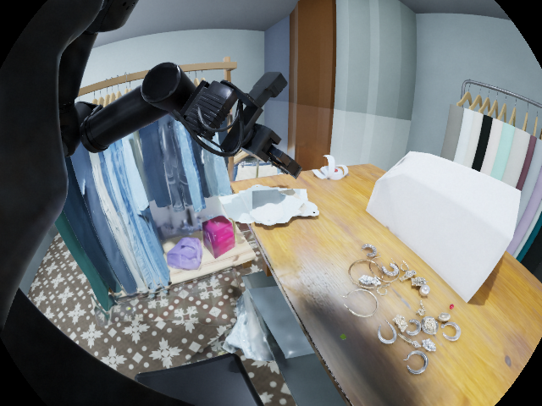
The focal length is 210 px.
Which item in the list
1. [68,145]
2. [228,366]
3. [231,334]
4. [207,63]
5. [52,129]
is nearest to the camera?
[52,129]

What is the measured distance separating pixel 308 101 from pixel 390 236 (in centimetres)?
216.4

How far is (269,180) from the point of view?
1.884 ft

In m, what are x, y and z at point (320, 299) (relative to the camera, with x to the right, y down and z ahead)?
(0.066, 0.127, 0.251)

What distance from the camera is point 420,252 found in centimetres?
29.9

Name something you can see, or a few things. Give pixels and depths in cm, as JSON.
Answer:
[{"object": "white tag", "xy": [290, 202], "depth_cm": 43.8}, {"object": "pink product box", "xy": [218, 239], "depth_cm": 143.6}, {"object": "white box", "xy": [478, 232], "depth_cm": 19.0}, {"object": "purple bag", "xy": [185, 255], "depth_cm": 124.7}]

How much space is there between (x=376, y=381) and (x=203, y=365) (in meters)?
0.91

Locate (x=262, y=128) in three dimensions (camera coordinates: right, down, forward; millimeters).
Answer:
(-16, -130, 351)

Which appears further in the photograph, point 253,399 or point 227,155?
point 253,399

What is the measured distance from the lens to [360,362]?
16.8 cm

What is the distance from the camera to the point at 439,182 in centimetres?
27.6

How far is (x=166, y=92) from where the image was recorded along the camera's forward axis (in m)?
0.26

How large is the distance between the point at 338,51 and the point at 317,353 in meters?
2.27

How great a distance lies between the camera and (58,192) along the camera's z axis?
0.306ft

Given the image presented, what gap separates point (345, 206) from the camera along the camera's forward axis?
45.4cm

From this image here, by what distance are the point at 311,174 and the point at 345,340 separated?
48.7 cm

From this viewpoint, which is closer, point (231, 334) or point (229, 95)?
point (229, 95)

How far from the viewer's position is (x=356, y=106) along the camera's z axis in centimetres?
178.1
